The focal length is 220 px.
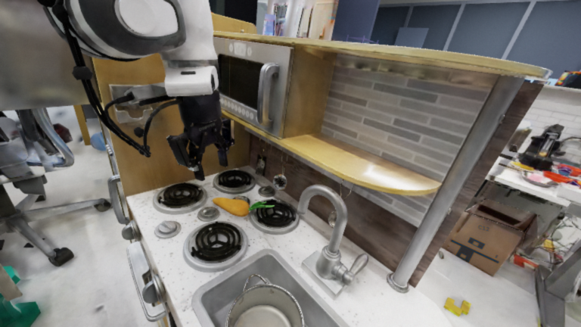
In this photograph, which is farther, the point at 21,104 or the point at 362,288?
the point at 21,104

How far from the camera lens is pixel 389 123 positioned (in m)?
0.394

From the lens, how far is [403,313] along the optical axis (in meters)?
0.402

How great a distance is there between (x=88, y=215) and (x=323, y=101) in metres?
1.487

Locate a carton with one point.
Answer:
(472,243)

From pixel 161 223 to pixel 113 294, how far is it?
2.279ft

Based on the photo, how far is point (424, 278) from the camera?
45.99 inches

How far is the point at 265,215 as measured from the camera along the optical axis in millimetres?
581

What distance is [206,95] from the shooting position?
1.213ft

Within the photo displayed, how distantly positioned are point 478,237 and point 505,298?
0.306m

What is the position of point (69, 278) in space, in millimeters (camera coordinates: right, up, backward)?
(-927, -483, -905)

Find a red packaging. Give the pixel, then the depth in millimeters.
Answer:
(516, 257), 1343 millimeters

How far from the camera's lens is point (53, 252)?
0.910 meters

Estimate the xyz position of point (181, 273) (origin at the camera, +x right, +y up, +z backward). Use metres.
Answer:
(-0.206, -0.209, -0.409)

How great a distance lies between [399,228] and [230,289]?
365 millimetres

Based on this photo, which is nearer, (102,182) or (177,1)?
(177,1)

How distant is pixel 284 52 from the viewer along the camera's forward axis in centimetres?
36.5

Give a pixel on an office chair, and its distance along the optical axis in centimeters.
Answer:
[29,154], 85.9 centimeters

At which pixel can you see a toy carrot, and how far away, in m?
(242, 206), 0.553 m

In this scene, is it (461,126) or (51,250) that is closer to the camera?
(461,126)

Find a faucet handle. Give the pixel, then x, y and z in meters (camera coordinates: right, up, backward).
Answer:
[349, 276], at (0.107, -0.207, -0.395)

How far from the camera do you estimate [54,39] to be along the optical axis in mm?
529

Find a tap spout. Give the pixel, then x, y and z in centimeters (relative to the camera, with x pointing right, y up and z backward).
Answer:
(340, 210), at (8.7, -8.0, -37.2)
